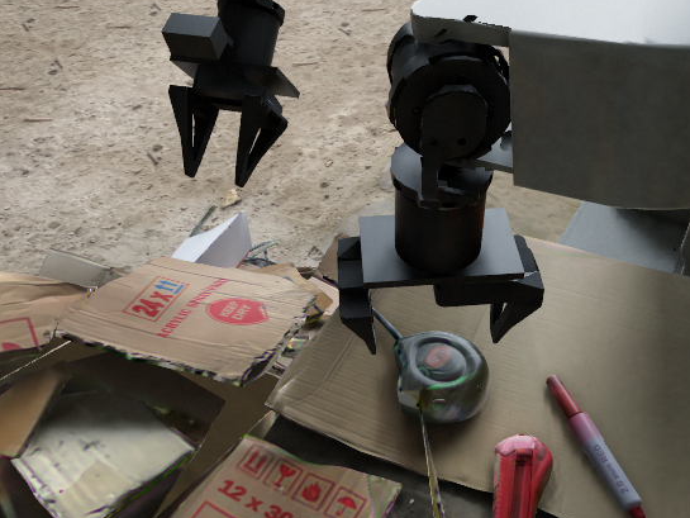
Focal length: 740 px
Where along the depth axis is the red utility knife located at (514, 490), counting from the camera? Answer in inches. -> 21.4 inches.
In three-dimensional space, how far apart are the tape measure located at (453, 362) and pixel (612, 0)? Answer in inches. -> 13.0 inches.
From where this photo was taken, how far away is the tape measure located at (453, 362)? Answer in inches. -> 23.7 inches.
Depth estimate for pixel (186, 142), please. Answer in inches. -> 26.2 inches.
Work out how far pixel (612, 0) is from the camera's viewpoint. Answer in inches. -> 13.8 inches.
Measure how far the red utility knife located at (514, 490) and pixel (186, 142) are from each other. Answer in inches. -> 15.8 inches.
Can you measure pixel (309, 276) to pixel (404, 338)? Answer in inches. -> 21.8 inches.
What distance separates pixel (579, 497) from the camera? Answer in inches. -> 21.3 inches.
